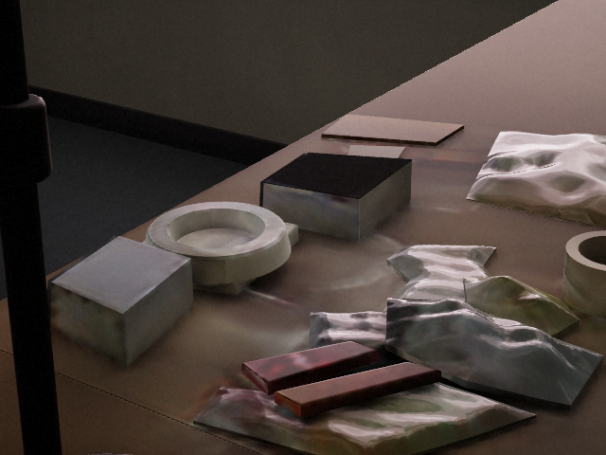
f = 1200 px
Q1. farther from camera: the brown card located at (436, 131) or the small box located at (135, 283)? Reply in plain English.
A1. That would be the brown card.

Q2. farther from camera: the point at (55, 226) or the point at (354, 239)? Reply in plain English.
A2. That would be the point at (55, 226).

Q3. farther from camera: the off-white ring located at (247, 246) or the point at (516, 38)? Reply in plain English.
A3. That would be the point at (516, 38).

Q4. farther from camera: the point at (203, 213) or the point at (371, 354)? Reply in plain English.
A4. That would be the point at (203, 213).

